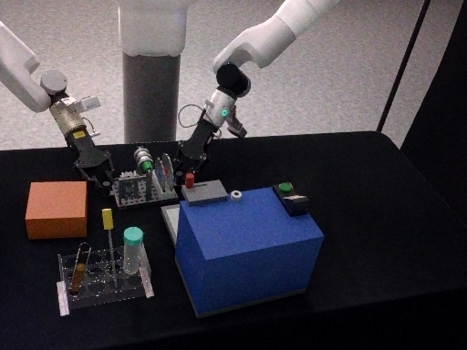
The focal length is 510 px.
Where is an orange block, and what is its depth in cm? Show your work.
Location: (58, 209)
Edge pixels: (26, 211), (87, 209)
Apparent span = √((87 - 26)² + (211 - 209)²) = 61 px
Real span ≈ 11.8 cm
Distance from the camera = focal length × real span / apparent span = 510 × 11.8 / 61 = 98.7 cm
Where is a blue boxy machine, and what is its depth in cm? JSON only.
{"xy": [226, 237], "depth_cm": 89.3}
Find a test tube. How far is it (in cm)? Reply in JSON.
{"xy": [77, 274], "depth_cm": 86.0}
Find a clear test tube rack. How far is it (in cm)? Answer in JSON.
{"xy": [103, 280], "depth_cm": 89.9}
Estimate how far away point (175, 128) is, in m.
1.635
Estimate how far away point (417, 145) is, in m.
1.831
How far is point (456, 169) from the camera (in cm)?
163.4
